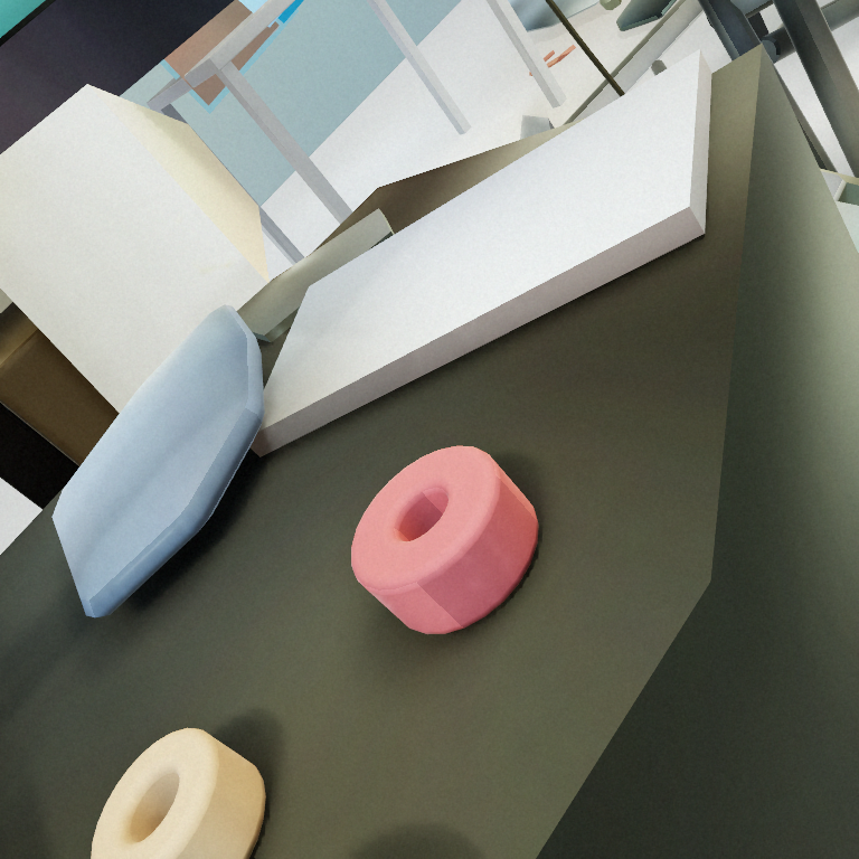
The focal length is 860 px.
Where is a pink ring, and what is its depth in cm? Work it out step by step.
Position in the image: (462, 553)
Edges: (383, 604), (509, 478)
Apparent size = √((509 - 383)² + (604 - 478)²) = 178 px
Actual size ≈ 3.1 cm
Distance from the camera = focal length · actual size / apparent size = 860 · 3.1 / 178 = 15.0 cm
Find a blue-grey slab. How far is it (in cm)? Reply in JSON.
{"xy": [145, 485], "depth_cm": 23.5}
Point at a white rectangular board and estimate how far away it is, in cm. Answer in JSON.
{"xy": [544, 255], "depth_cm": 21.2}
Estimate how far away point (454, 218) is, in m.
0.269
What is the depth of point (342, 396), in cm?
23.5
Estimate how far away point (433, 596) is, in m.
0.144
